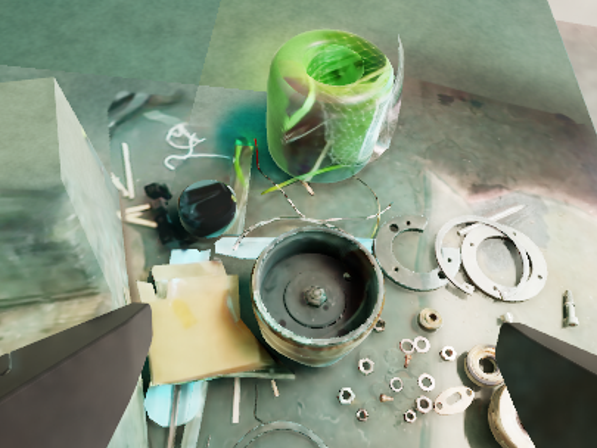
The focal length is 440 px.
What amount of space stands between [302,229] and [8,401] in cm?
27.7

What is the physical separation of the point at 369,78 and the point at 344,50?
4.6cm

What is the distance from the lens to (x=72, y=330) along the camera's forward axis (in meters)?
0.083

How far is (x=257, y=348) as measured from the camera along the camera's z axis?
330 millimetres

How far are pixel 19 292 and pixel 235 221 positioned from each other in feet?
0.603

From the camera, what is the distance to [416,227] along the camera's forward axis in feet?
1.386

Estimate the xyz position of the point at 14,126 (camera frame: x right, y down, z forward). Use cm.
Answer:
(-17.9, -6.2, 28.1)

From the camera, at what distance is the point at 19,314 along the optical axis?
29.3 centimetres

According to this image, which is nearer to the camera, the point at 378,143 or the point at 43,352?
the point at 43,352

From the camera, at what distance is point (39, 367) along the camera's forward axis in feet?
0.221

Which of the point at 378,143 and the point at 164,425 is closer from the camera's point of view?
the point at 164,425

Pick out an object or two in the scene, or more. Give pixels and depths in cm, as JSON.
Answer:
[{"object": "black cap", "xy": [217, 211], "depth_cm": 39.6}, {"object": "cardboard sheet", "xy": [198, 351], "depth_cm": 31.6}, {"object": "large motor housing", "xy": [294, 291], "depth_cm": 33.7}, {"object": "small gasket plate", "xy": [459, 406], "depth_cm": 33.9}]

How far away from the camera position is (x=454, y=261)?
0.405 metres

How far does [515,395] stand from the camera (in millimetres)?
98

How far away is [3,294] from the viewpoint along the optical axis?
28.7 centimetres

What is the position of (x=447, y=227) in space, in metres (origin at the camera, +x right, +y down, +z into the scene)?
(0.144, 0.004, 0.422)

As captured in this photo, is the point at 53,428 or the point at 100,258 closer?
the point at 53,428

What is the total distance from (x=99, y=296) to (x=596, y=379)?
0.299 m
